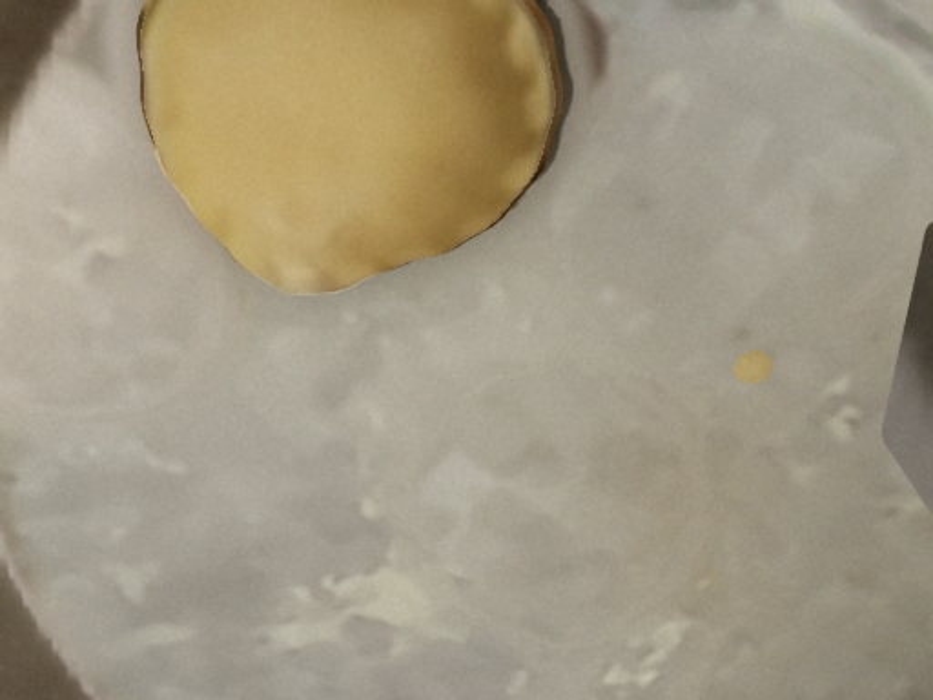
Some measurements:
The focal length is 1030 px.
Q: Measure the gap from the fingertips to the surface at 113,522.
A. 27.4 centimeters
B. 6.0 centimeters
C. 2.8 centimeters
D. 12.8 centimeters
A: D
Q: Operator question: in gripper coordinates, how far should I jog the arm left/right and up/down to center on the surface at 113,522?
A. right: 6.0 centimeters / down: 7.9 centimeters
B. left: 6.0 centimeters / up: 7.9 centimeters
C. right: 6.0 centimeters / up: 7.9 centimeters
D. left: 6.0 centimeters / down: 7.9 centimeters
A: D
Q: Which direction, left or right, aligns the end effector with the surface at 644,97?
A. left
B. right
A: B
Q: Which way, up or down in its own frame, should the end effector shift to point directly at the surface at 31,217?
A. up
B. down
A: B
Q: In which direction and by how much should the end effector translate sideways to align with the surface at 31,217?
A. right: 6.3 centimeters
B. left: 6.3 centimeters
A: B
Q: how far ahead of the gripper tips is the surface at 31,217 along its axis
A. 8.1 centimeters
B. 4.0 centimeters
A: A
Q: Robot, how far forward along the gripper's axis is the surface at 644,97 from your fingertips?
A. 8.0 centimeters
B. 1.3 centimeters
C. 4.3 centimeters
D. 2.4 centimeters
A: A
